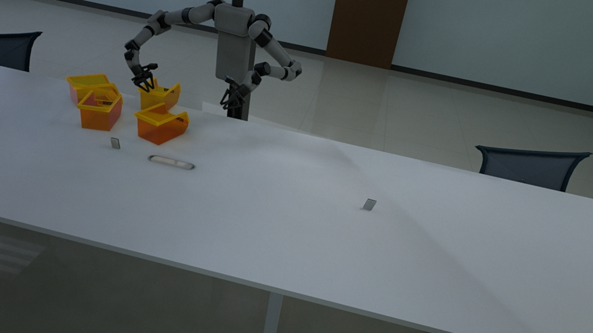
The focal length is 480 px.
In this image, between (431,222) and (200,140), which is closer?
(431,222)

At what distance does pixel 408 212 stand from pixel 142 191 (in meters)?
1.134

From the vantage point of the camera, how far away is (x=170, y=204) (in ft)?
6.252

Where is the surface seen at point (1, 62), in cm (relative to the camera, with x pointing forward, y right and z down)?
(292.7, -179.9, -63.7)

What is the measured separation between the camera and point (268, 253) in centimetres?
174.0

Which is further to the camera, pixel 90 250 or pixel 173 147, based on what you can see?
pixel 90 250

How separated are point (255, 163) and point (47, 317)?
1.216 m

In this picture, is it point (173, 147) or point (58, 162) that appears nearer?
point (58, 162)

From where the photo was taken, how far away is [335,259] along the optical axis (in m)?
1.770

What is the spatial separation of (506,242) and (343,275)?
0.800 m

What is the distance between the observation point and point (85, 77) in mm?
2557

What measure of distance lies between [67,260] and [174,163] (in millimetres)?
963

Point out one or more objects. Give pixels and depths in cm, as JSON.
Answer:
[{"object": "cable port", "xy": [165, 162], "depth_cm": 216.9}, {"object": "yellow-orange bin", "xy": [164, 127], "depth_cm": 227.4}]

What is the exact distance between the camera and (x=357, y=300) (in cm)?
160.4

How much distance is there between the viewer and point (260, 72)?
223.4 centimetres

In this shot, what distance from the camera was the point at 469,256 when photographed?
190.6 cm

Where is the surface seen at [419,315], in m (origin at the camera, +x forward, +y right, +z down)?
(1.588, 0.406, 0.494)

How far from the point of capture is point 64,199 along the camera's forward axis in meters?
1.832
